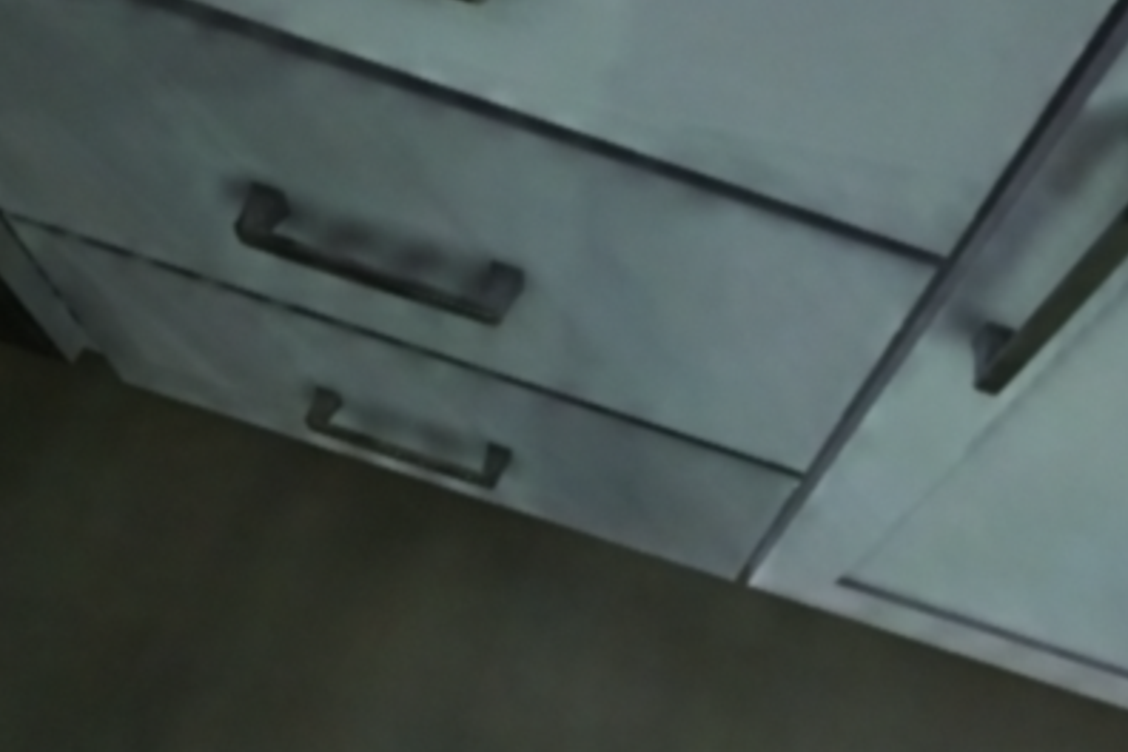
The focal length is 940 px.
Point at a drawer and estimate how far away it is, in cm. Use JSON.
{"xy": [200, 354], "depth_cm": 68.1}
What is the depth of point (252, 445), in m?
0.885
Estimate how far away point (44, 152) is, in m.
0.513
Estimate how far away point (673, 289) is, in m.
0.465
